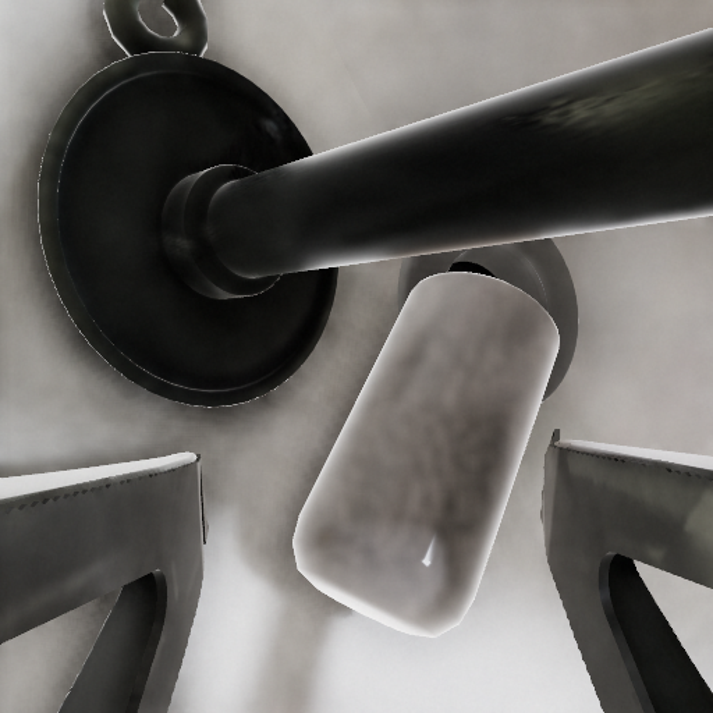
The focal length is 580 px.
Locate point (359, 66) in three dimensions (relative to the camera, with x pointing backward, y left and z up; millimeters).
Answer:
(-114, -1, 57)

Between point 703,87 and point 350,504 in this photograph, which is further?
point 350,504

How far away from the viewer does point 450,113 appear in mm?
54

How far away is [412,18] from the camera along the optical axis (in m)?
0.120

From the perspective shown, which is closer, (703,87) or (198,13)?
(703,87)

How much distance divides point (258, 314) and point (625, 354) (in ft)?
0.318

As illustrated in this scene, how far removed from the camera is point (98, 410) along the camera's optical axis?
0.084m

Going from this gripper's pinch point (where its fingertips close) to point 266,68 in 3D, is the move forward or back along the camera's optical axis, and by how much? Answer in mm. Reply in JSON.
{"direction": "forward", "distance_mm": 22}

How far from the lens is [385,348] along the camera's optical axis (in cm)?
9.9

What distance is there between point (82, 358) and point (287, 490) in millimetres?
39

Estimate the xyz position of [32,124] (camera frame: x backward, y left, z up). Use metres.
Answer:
(-0.078, 0.043, 0.031)

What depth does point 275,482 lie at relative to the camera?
3.90 inches

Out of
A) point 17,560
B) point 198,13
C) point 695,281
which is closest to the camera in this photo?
point 17,560

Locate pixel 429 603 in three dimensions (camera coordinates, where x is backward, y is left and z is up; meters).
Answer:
(-0.076, -0.010, -0.032)

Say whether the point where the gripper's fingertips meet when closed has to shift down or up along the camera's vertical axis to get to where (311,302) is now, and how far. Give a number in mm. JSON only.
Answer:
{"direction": "up", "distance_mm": 28}

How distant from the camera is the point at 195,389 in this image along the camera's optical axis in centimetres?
8.3

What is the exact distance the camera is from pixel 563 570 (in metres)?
0.072

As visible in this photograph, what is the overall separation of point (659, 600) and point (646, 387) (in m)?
0.049

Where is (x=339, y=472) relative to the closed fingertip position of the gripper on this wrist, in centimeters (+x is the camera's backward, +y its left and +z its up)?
(-0.4, 0.5, 0.2)

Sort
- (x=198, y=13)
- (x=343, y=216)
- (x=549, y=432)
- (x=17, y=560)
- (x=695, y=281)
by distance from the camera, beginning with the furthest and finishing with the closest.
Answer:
1. (x=695, y=281)
2. (x=549, y=432)
3. (x=198, y=13)
4. (x=343, y=216)
5. (x=17, y=560)

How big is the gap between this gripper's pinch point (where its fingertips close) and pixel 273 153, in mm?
56

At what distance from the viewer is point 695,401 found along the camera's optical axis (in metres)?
0.145

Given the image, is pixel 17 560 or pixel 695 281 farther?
pixel 695 281

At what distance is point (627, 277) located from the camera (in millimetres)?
147

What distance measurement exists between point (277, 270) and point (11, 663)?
0.058 metres

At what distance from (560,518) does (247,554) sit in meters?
0.049

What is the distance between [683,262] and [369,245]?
0.408 feet
